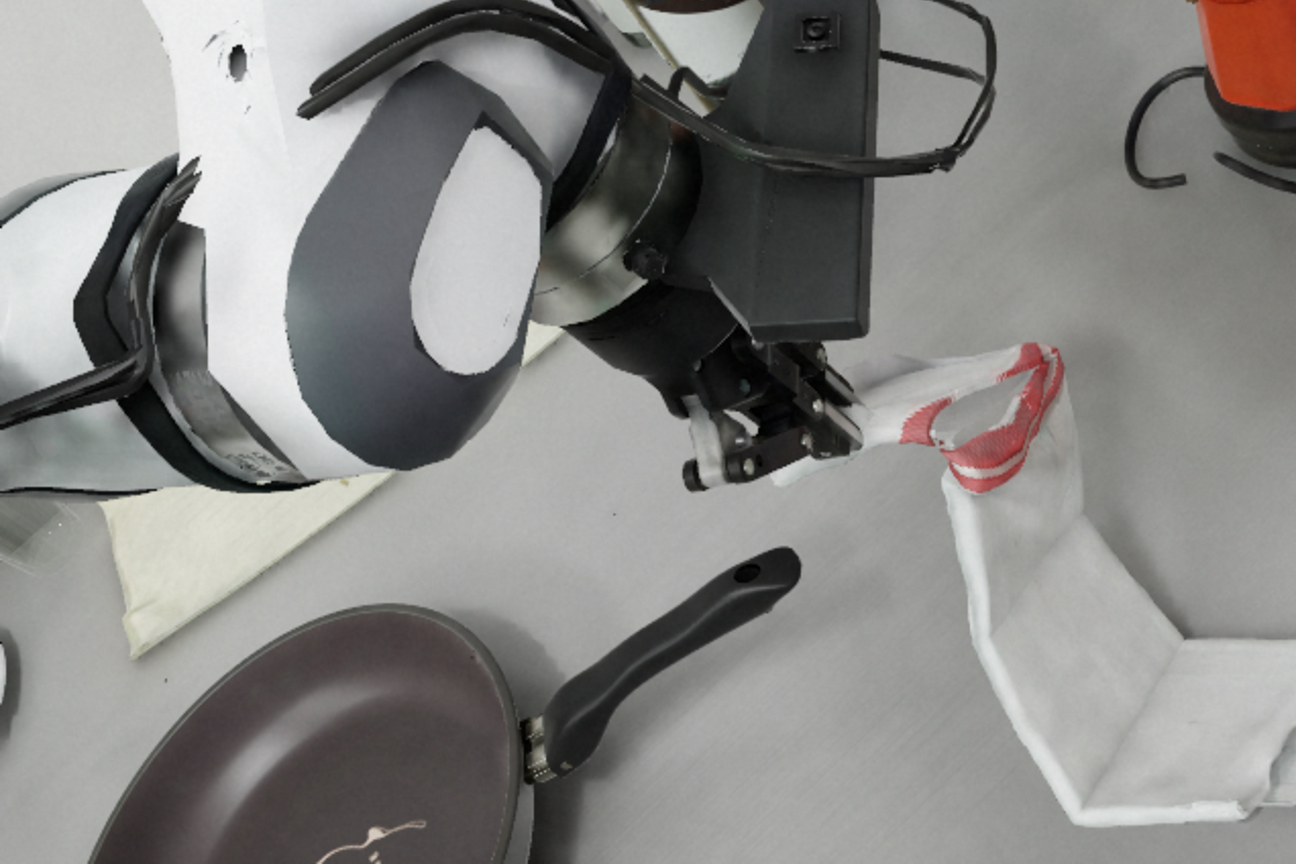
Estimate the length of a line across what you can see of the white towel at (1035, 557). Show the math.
Actual size: about 27.8 cm
Edges: (844, 368), (1288, 806)
Apparent size = sqrt((1288 - 844)^2 + (806 - 368)^2) = 624 px
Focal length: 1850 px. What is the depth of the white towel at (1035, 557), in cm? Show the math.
Distance from the camera = focal length * actual size / apparent size = 1850 * 27.8 / 624 = 82.4 cm
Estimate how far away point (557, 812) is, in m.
1.019
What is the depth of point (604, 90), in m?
0.559
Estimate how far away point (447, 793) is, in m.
1.061
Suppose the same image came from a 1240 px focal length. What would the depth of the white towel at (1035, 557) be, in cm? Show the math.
Distance from the camera = focal length * actual size / apparent size = 1240 * 27.8 / 624 = 55.2 cm
